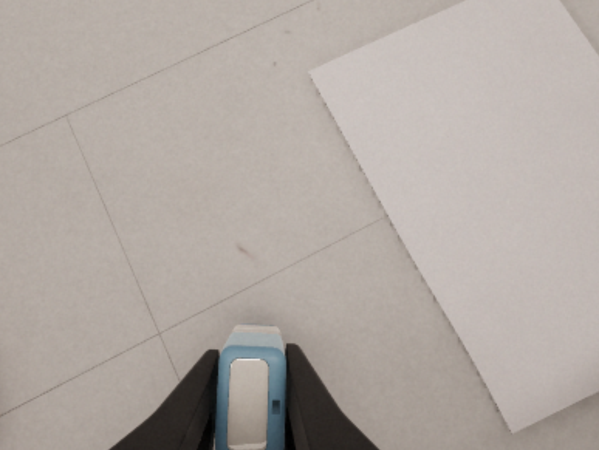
* **distance from camera to the white paper sheet at pixel (492, 215):** 15.9 cm
* **range offset the point at (537, 135) behind the point at (277, 388):** 8.0 cm
* **the point at (446, 95) camera distance:** 16.6 cm
* **camera-to-point at (448, 317) distance:** 15.2 cm
* **larger camera distance the point at (510, 207) or the point at (318, 443):** the point at (510, 207)
